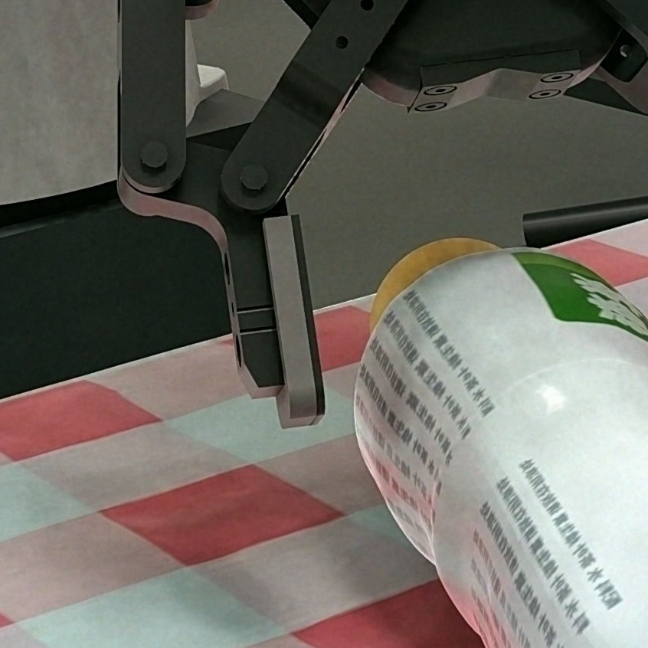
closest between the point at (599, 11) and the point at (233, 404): the point at (599, 11)
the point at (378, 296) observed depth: 59.2 centimetres
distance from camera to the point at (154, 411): 65.4 centimetres
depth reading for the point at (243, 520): 58.4 centimetres
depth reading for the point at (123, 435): 64.1 centimetres
